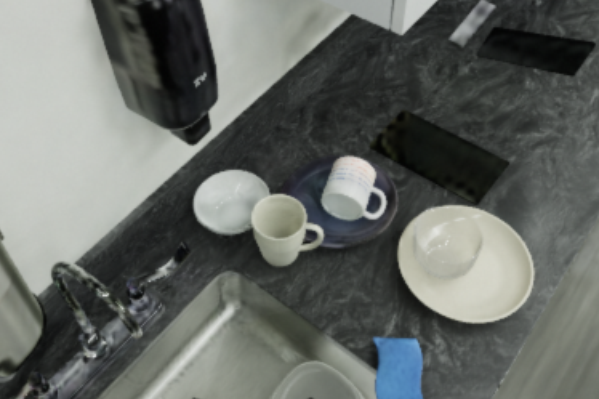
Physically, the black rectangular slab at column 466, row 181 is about 0.24 m in length.
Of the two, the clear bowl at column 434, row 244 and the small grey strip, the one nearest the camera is the clear bowl.
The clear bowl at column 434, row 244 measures 0.12 m across.
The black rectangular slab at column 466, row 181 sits 1.30 m from the camera.
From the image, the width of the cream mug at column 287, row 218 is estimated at 0.10 m.
